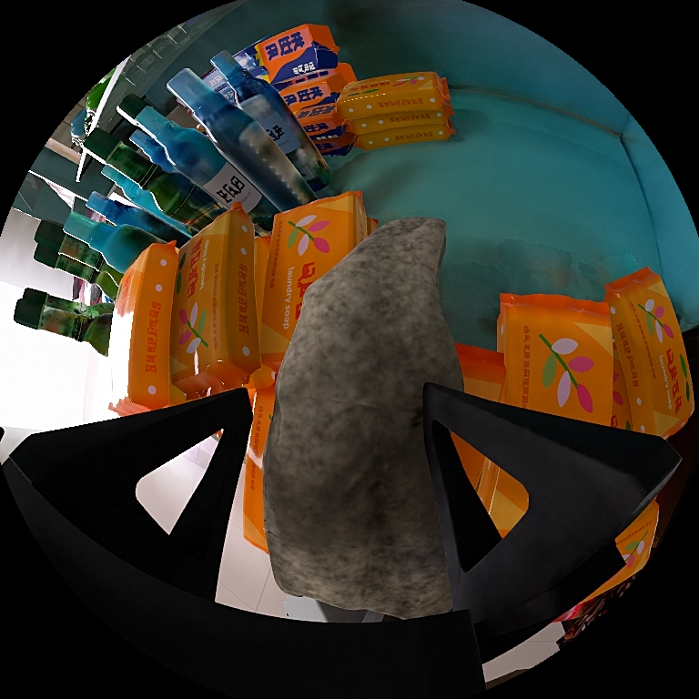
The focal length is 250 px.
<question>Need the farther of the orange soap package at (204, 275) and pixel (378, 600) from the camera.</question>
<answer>orange soap package at (204, 275)</answer>
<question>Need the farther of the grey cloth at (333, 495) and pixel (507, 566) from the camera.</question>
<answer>grey cloth at (333, 495)</answer>
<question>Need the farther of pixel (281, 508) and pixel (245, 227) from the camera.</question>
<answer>pixel (245, 227)</answer>
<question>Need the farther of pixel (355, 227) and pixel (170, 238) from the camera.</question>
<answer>pixel (170, 238)</answer>
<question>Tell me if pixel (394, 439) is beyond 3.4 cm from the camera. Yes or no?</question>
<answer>Yes</answer>
